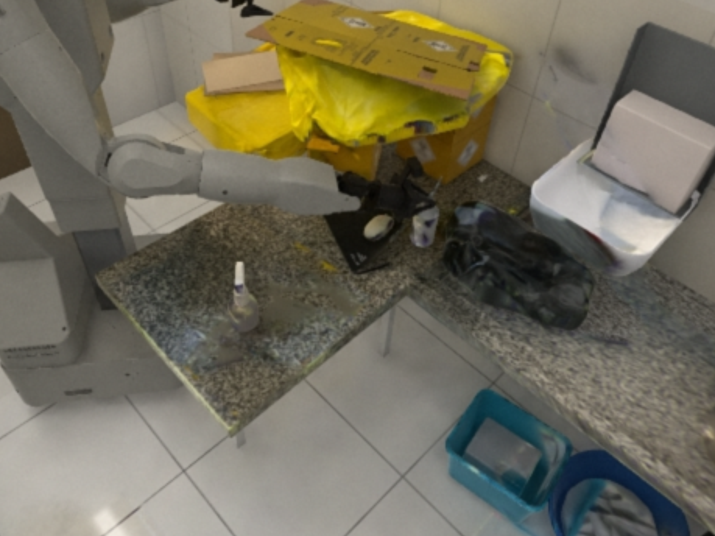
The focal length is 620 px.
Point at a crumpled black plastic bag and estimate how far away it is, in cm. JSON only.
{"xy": [514, 251], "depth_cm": 145.9}
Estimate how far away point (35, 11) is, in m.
1.071
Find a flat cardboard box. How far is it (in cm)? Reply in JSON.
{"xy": [346, 24], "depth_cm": 147.0}
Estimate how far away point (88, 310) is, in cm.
187.2
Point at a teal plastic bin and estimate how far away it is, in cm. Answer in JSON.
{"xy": [553, 451], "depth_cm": 181.0}
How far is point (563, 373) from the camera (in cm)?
129.4
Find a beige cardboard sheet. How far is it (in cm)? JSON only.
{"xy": [218, 80], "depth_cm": 188.1}
